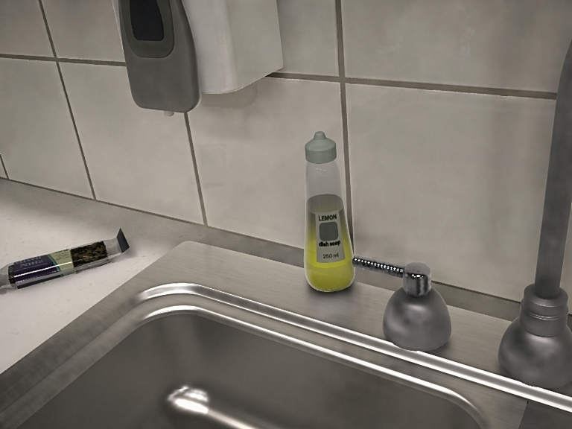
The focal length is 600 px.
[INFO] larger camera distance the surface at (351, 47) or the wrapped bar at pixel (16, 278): the wrapped bar at pixel (16, 278)
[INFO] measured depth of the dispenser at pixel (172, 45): 50.4 cm
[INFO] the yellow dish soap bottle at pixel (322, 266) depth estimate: 58.3 cm
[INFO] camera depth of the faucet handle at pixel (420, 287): 50.3 cm
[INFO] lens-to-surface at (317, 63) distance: 56.1 cm
